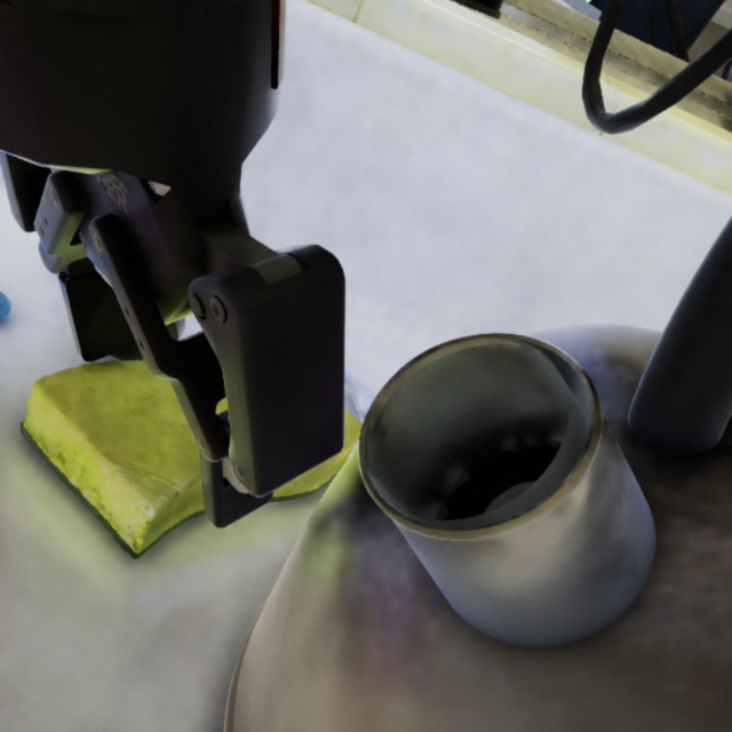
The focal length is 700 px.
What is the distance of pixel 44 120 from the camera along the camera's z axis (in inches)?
5.32

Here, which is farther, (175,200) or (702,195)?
(702,195)

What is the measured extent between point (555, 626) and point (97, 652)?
0.452 ft

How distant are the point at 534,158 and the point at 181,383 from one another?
29.4 centimetres

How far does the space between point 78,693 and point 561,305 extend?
33.8 cm

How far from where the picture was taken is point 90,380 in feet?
0.83

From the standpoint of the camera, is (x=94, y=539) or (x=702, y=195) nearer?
(x=94, y=539)

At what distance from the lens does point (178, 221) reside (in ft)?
0.50

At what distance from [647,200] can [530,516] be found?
372 mm

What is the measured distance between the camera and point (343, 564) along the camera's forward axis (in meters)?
0.15

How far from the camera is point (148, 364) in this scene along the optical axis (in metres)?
0.18

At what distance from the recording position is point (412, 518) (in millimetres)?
93

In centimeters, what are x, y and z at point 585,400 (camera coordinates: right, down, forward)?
(3.3, 0.5, 10.7)

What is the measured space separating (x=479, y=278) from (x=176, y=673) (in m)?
0.29

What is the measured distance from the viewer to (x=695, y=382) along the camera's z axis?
0.375 ft

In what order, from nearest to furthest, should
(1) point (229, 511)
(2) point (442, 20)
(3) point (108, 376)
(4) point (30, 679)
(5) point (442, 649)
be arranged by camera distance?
1. (5) point (442, 649)
2. (4) point (30, 679)
3. (1) point (229, 511)
4. (3) point (108, 376)
5. (2) point (442, 20)

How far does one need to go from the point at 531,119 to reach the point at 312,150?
0.12 metres

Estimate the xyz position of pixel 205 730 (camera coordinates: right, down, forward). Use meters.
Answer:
(-0.042, 0.096, 0.184)

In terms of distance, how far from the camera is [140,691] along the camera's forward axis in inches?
7.31

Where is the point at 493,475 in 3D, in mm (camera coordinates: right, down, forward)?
(24, 21, 134)

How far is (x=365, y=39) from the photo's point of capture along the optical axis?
1.266ft

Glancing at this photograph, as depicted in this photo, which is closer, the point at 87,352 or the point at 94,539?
the point at 94,539

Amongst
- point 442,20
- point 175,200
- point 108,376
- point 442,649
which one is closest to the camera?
point 442,649
